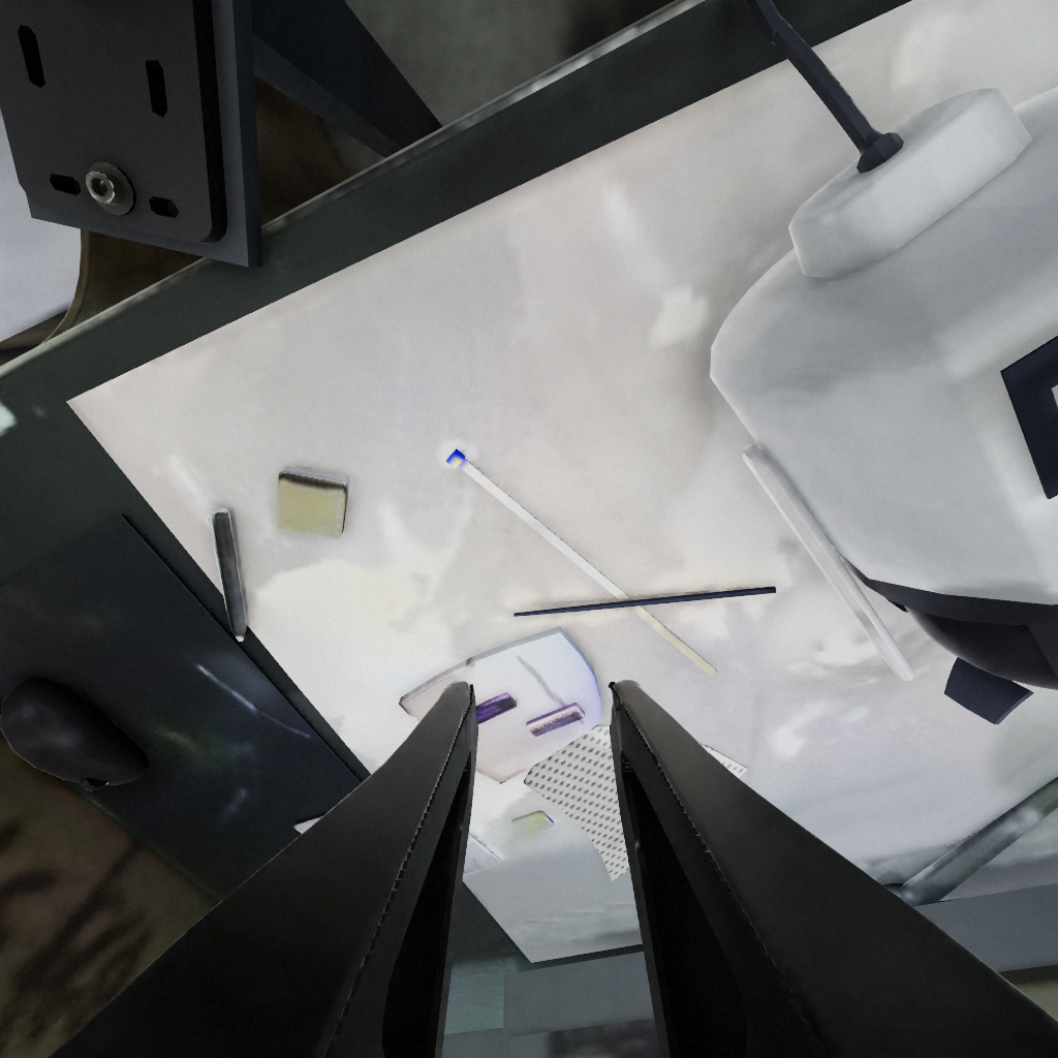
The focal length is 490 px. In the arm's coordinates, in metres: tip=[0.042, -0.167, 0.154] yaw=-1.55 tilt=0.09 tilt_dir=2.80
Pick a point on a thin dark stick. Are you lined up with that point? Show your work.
Thin dark stick: pixel (573, 609)
Where the gripper would land: (546, 446)
Gap right in the image: about 0.018 m
Gap up in the image: about -0.094 m
Image right, in the arm's axes = (cos(yaw), sin(yaw)) = (cos(-1.55), sin(-1.55)) = (0.021, -1.000)
Image up, in the arm's axes = (-sin(yaw), cos(yaw)) = (1.000, 0.021)
Move = gap right * image right + gap up * image up = 0.018 * (0.021, -1.000) + (-0.094) * (1.000, 0.021) = (-0.094, -0.020) m
Goal = tip + move = (0.042, -0.167) + (-0.094, -0.020) = (-0.052, -0.187) m
Length of the move = sqrt((-0.094)^2 + (-0.020)^2) = 0.096 m
Lined up (within 0.02 m)? 0.096 >= 0.02, so no
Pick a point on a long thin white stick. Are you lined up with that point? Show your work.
Long thin white stick: pixel (615, 590)
Where the gripper would land: (546, 446)
Gap right in the image: about 0.041 m
Gap up in the image: about -0.084 m
Image right, in the arm's axes = (cos(yaw), sin(yaw)) = (cos(-1.55), sin(-1.55)) = (0.021, -1.000)
Image up, in the arm's axes = (-sin(yaw), cos(yaw)) = (1.000, 0.021)
Move = gap right * image right + gap up * image up = 0.041 * (0.021, -1.000) + (-0.084) * (1.000, 0.021) = (-0.083, -0.043) m
Goal = tip + move = (0.042, -0.167) + (-0.083, -0.043) = (-0.041, -0.210) m
Length of the move = sqrt((-0.083)^2 + (-0.043)^2) = 0.093 m
Lined up (within 0.02 m)? 0.093 >= 0.02, so no
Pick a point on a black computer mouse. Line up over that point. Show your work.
Black computer mouse: pixel (49, 726)
Where the gripper would land: (546, 446)
Gap right in the image: about -0.316 m
Gap up in the image: about -0.183 m
Image right, in the arm's axes = (cos(yaw), sin(yaw)) = (cos(-1.55), sin(-1.55)) = (0.021, -1.000)
Image up, in the arm's axes = (-sin(yaw), cos(yaw)) = (1.000, 0.021)
Move = gap right * image right + gap up * image up = -0.316 * (0.021, -1.000) + (-0.183) * (1.000, 0.021) = (-0.190, 0.312) m
Goal = tip + move = (0.042, -0.167) + (-0.190, 0.312) = (-0.148, 0.145) m
Length of the move = sqrt((-0.190)^2 + 0.312^2) = 0.365 m
Lined up to begin with (within 0.02 m)? 0.365 >= 0.02, so no
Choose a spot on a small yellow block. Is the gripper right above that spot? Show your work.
Small yellow block: pixel (316, 502)
Where the gripper would land: (546, 446)
Gap right in the image: about -0.117 m
Gap up in the image: about -0.029 m
Image right, in the arm's axes = (cos(yaw), sin(yaw)) = (cos(-1.55), sin(-1.55)) = (0.021, -1.000)
Image up, in the arm's axes = (-sin(yaw), cos(yaw)) = (1.000, 0.021)
Move = gap right * image right + gap up * image up = -0.117 * (0.021, -1.000) + (-0.029) * (1.000, 0.021) = (-0.031, 0.116) m
Goal = tip + move = (0.042, -0.167) + (-0.031, 0.116) = (0.011, -0.051) m
Length of the move = sqrt((-0.031)^2 + 0.116^2) = 0.120 m
Lined up (within 0.02 m)? 0.120 >= 0.02, so no
